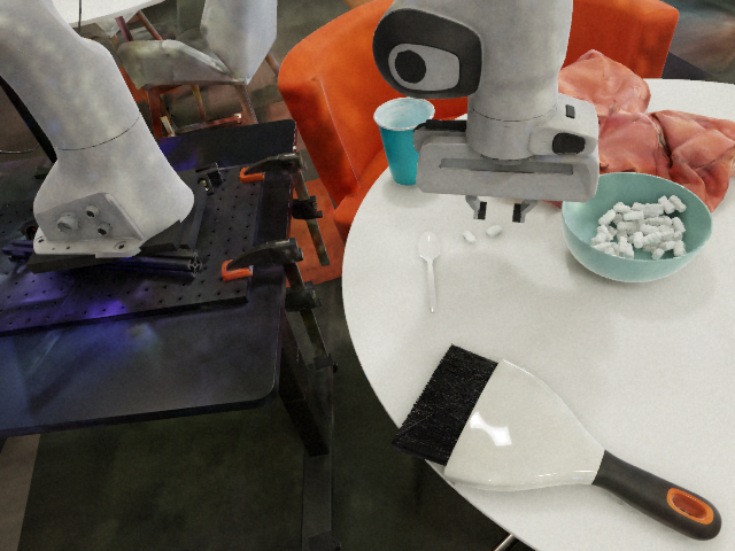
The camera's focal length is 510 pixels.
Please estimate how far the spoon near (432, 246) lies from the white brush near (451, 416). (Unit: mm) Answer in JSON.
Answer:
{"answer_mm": 279}
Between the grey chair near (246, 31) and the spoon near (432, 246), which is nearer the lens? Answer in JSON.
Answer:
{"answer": "spoon"}
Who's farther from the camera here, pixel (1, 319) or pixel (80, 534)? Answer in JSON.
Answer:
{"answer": "pixel (80, 534)"}
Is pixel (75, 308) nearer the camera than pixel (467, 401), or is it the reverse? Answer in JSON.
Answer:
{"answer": "pixel (467, 401)"}
